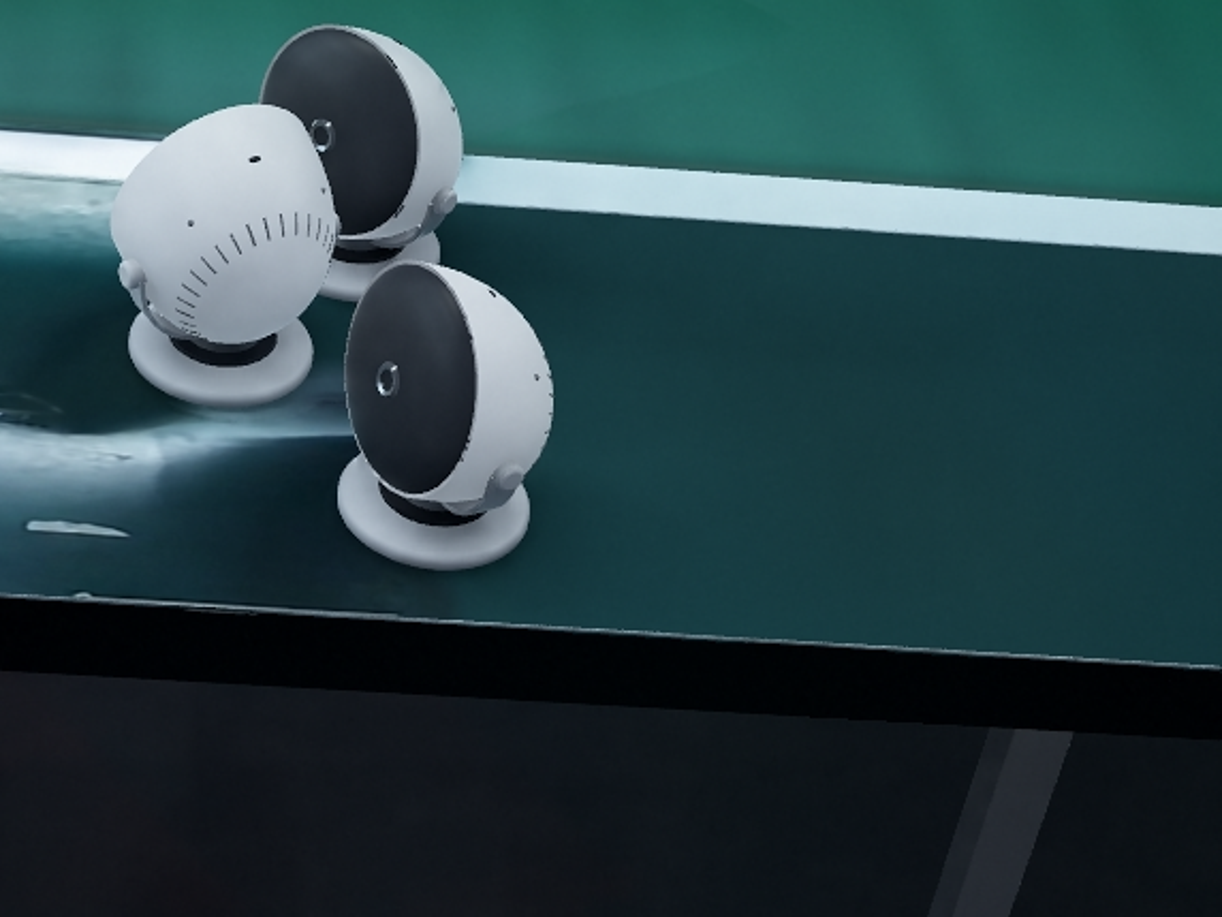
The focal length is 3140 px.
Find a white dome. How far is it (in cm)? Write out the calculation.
Position in the image: (218, 278)
Endpoints: (208, 115), (252, 406)
Size in the image = sqrt((252 - 208)^2 + (406 - 115)^2) = 294 px
True size ≈ 15.4 cm
Depth = focal length * true size / size in the image = 3140 * 15.4 / 294 = 164.5 cm
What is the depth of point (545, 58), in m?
1.923
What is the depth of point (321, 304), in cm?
169.7
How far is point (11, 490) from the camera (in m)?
1.547
